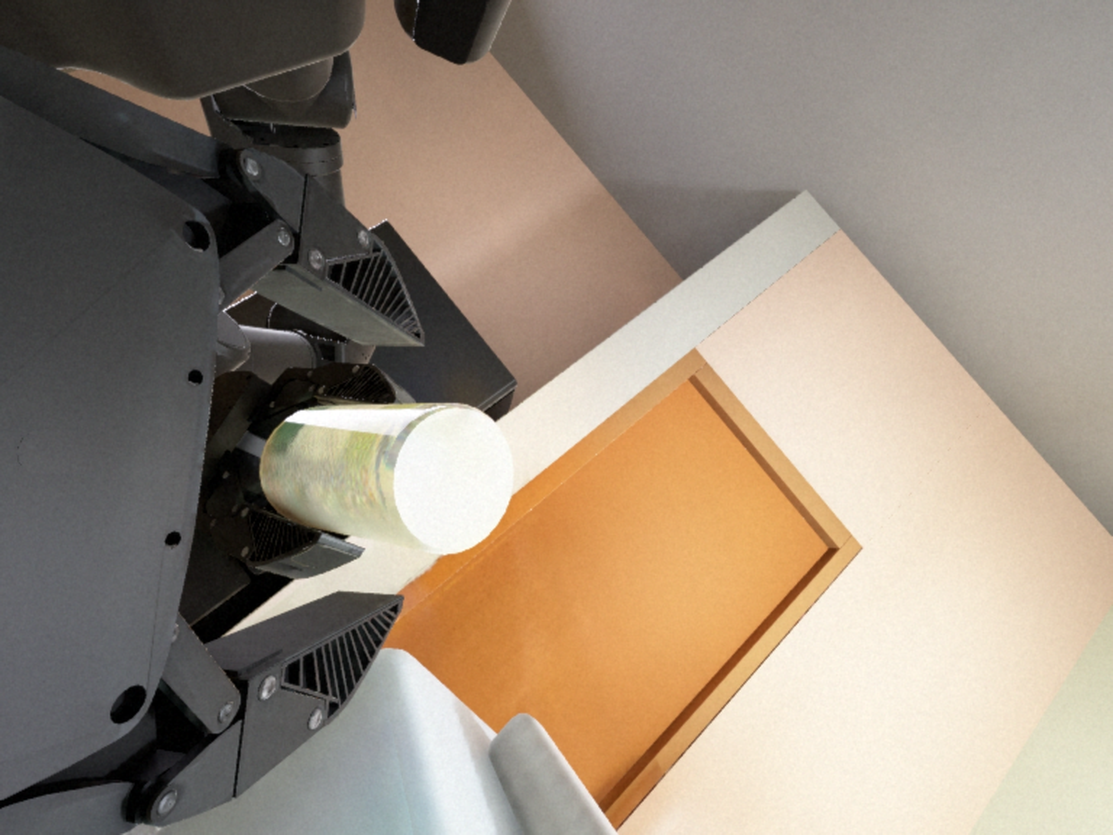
**Does the pale yellow cup measure less than 4.1 centimetres from side to side?**
no

